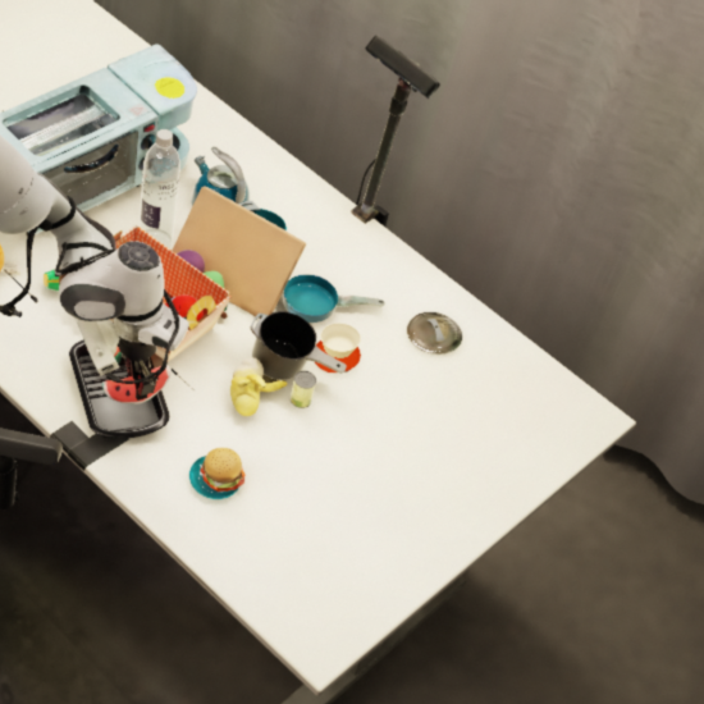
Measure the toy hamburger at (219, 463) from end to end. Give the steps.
Real size ≈ 8.0 cm
Endpoints: (215, 448), (228, 490)
Size in the image = √((228 - 215)² + (490 - 448)²) = 44 px
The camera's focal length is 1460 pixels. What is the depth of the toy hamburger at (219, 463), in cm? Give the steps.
Distance from the camera = focal length × real size / size in the image = 1460 × 8.0 / 44 = 265.5 cm
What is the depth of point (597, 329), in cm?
360.3
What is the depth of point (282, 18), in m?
3.60
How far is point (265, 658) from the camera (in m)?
3.37
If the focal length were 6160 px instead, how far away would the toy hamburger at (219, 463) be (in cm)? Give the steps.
Distance from the camera = focal length × real size / size in the image = 6160 × 8.0 / 44 = 1120.0 cm
